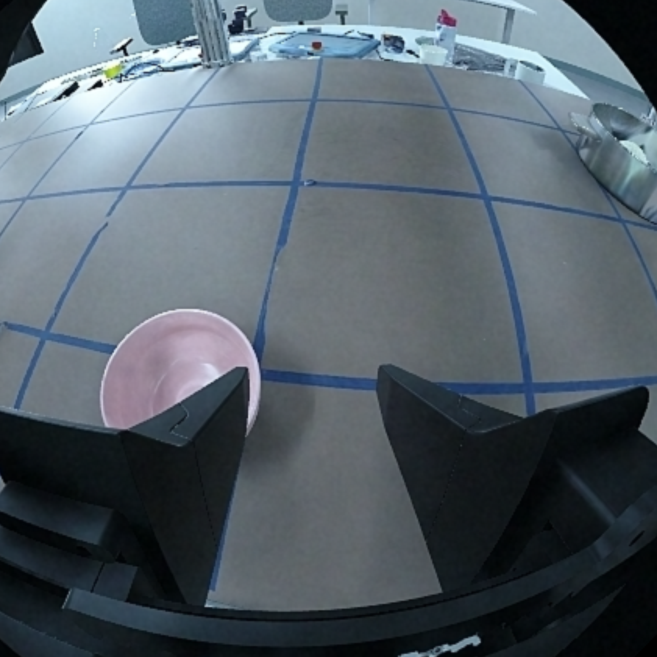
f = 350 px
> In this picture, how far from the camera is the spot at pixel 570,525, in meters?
Depth: 0.038 m.
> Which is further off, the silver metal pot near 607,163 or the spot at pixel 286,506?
The silver metal pot near 607,163 is more distant.
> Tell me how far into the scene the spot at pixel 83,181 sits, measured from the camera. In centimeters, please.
Its depth is about 42.3 cm.
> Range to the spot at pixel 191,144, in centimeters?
Approximately 45.1 cm.
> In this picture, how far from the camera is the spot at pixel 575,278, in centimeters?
Its depth is about 32.8 cm.
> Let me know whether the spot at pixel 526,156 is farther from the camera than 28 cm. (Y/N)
Y
